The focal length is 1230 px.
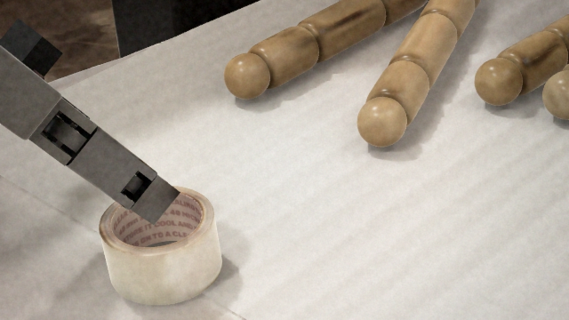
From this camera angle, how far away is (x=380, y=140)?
1103 mm

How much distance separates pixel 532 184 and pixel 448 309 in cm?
18.6

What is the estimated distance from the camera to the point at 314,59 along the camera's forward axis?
1.237 metres

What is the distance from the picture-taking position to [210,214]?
959mm

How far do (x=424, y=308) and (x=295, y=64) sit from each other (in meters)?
0.370

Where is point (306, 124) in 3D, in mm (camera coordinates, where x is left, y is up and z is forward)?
(-21, 33, 1168)

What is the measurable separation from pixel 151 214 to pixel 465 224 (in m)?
0.261

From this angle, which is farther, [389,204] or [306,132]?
[306,132]

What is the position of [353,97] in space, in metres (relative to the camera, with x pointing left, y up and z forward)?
(-0.068, 0.062, 1.207)

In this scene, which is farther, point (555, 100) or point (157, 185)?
point (555, 100)

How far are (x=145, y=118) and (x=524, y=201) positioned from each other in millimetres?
382

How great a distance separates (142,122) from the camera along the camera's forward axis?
3.913 ft

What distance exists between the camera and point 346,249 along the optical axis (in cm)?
99.6

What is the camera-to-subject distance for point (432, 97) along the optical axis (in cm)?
119.7

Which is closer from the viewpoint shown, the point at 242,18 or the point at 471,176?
the point at 471,176

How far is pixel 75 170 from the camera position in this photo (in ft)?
2.837

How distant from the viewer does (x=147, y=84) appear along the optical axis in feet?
4.124
